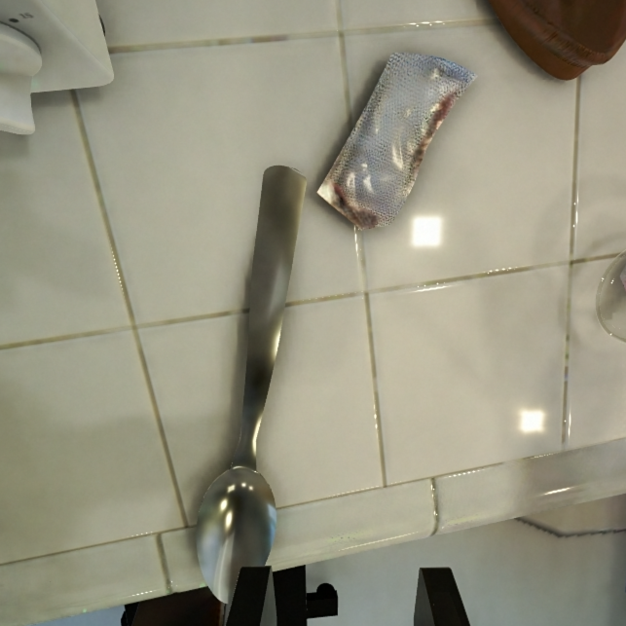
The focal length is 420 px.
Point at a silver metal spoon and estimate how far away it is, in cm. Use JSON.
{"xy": [246, 523], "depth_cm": 22.4}
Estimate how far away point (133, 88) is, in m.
0.169
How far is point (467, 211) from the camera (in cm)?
20.4
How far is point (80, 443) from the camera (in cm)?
20.4
